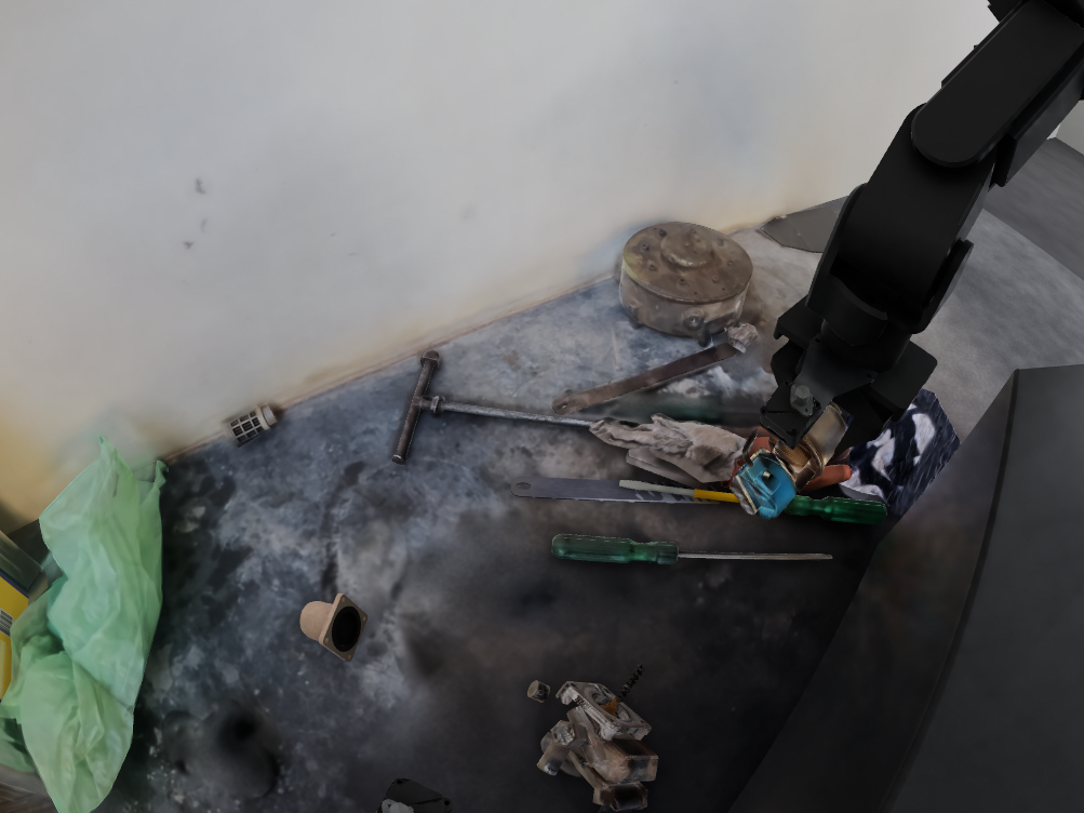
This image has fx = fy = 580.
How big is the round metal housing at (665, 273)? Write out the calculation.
True size ≈ 14.6 cm
Edge pixels: (622, 258), (743, 302)
Size in pixels = √((743 - 622)² + (302 - 258)²) = 129 px
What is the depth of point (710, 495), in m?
0.488
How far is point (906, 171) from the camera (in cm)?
26.2
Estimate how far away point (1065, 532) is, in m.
0.192
